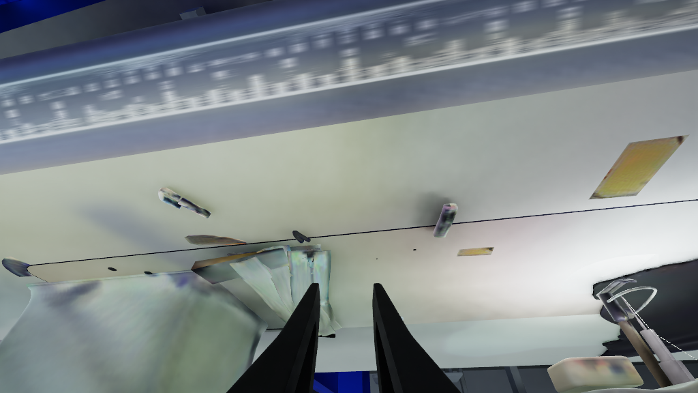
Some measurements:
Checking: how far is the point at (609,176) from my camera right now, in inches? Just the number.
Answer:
5.1
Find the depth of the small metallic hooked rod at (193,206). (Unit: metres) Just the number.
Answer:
0.140
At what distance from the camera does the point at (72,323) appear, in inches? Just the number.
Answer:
7.6
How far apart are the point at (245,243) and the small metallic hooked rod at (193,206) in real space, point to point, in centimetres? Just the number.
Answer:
4.4
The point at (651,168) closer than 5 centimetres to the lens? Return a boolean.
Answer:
false
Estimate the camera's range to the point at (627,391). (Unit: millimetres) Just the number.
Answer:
137
